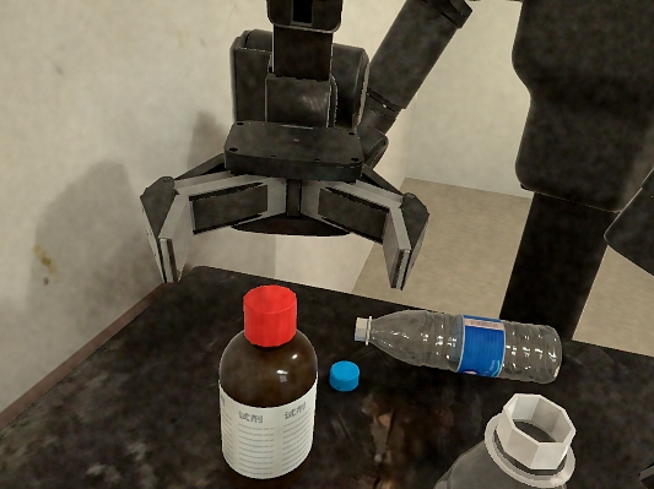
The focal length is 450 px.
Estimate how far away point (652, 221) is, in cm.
14.6
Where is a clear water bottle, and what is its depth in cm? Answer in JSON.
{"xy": [525, 353], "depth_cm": 47.2}
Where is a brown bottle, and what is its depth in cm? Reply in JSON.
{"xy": [263, 441], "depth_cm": 32.2}
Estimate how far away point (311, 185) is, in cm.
26.8
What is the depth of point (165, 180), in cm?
24.1
